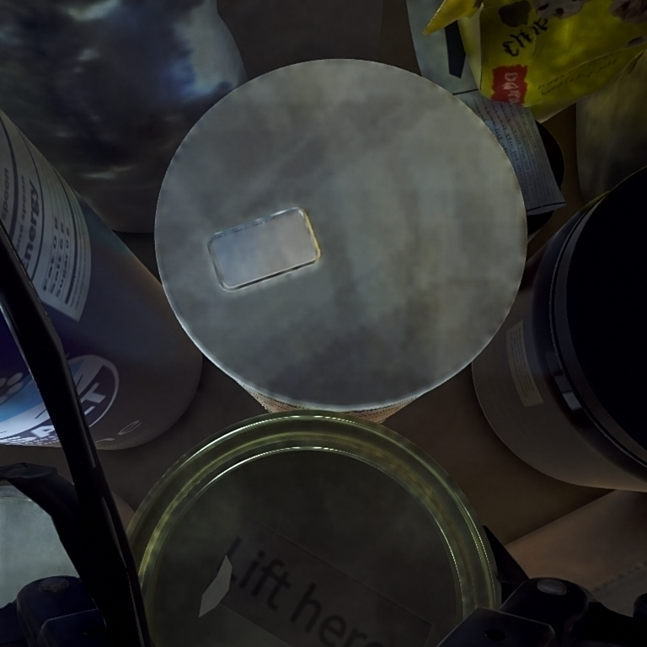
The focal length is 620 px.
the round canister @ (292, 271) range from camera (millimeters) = 135
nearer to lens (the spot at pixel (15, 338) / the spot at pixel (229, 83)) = spot at pixel (15, 338)
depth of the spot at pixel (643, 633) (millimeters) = 104
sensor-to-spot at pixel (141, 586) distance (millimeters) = 122
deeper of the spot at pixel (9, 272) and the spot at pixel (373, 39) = spot at pixel (373, 39)
